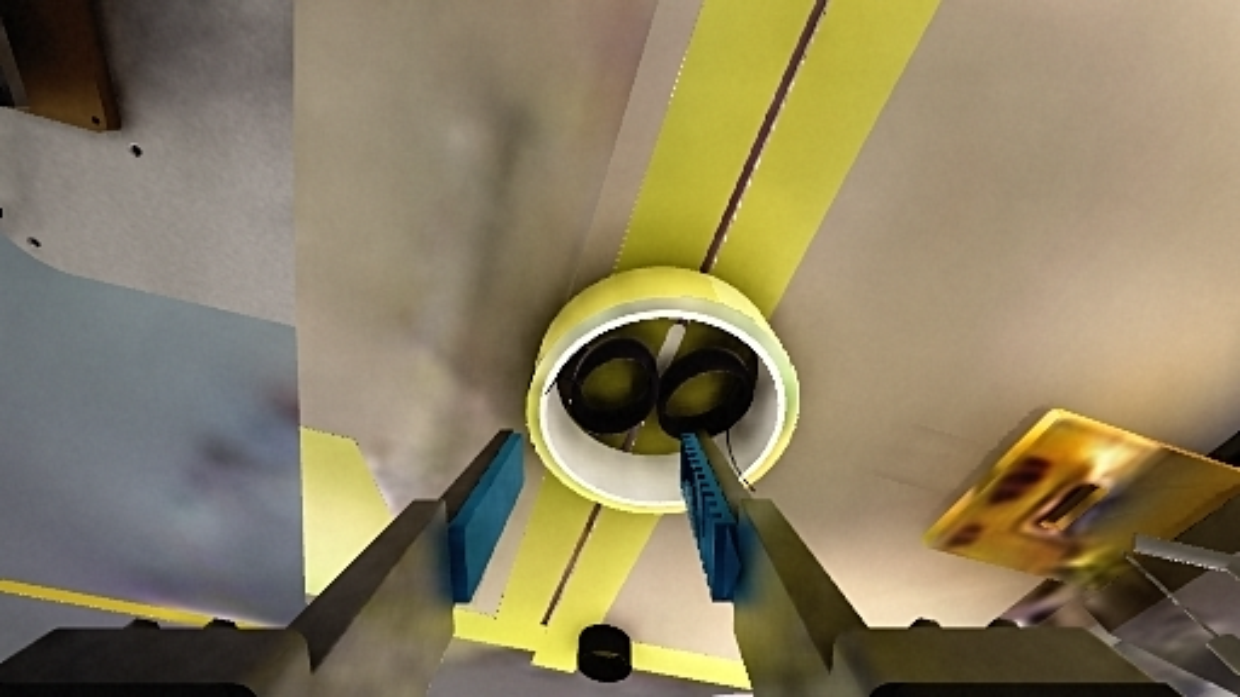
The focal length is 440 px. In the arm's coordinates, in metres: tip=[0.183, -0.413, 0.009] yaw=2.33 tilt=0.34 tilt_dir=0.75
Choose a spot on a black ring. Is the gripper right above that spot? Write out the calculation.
Black ring: at (691, 369)
Where the gripper would land: (607, 381)
Gap right in the image ≈ 0.029 m
Gap up in the image ≈ 0.013 m
Image right, in the arm's axes = (cos(yaw), sin(yaw)) = (cos(2.33), sin(2.33)) = (-0.688, 0.725)
Image up, in the arm's axes = (-sin(yaw), cos(yaw)) = (-0.725, -0.688)
Move = gap right × image right + gap up × image up = 0.029 × (-0.688, 0.725) + 0.013 × (-0.725, -0.688) = (-0.029, 0.012) m
Target = tip + move = (0.183, -0.413) + (-0.029, 0.012) = (0.154, -0.401) m
Distance to move = √((-0.029)² + 0.012²) = 0.031 m
Lined up (within 0.02 m)? 0.031 ≥ 0.02, so no
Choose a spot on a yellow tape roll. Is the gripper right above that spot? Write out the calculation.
Yellow tape roll: at (553, 439)
Where the gripper would land: (607, 381)
Gap right in the image ≈ -0.017 m
Gap up in the image ≈ -0.008 m
Image right, in the arm's axes = (cos(yaw), sin(yaw)) = (cos(2.33), sin(2.33)) = (-0.688, 0.725)
Image up, in the arm's axes = (-sin(yaw), cos(yaw)) = (-0.725, -0.688)
Move = gap right × image right + gap up × image up = -0.017 × (-0.688, 0.725) + (-0.008) × (-0.725, -0.688) = (0.017, -0.007) m
Target = tip + move = (0.183, -0.413) + (0.017, -0.007) = (0.200, -0.420) m
Distance to move = √(0.017² + (-0.007)²) = 0.018 m
Lined up (within 0.02 m)? 0.018 < 0.02, so yes
